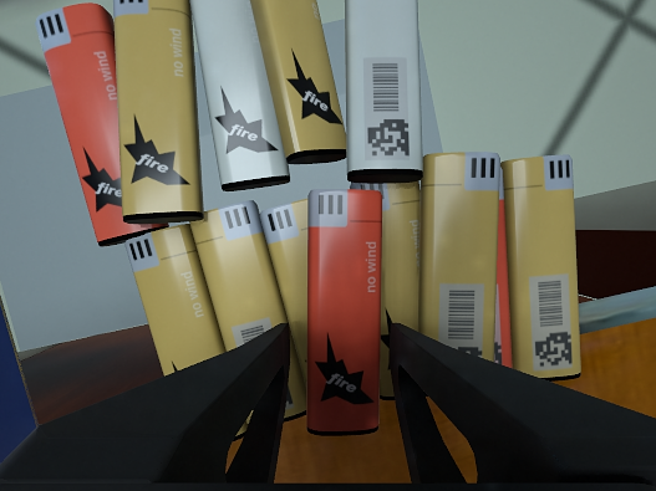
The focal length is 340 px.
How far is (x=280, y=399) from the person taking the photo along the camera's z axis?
95 mm

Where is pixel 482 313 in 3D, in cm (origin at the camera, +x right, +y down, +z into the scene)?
(5.0, 2.2, 11.0)

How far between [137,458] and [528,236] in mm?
126

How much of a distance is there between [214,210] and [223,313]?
37 millimetres

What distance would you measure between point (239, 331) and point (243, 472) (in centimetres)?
4.8

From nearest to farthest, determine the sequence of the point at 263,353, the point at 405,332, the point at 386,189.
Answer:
the point at 263,353 → the point at 405,332 → the point at 386,189

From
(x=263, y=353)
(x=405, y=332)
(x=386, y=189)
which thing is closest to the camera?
(x=263, y=353)

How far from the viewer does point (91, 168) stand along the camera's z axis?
4.63 inches

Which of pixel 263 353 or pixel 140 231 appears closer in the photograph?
pixel 263 353

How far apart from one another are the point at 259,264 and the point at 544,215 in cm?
10.1

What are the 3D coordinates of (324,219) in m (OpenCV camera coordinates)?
(-0.001, -0.008, 0.108)

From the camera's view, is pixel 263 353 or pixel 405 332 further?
pixel 405 332

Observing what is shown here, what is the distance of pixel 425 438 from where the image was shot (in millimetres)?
87

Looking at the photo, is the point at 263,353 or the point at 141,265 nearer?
the point at 263,353

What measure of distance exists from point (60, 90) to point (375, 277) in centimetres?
12.5

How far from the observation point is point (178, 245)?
11.9 cm

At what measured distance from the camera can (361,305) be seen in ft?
0.360

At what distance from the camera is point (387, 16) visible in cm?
11.1

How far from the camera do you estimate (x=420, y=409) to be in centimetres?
9.2

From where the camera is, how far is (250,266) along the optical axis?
0.120 m

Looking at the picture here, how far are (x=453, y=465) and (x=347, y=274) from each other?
5.7 cm

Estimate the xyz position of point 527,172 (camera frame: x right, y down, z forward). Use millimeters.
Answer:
(69, -25, 118)

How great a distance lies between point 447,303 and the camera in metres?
0.110
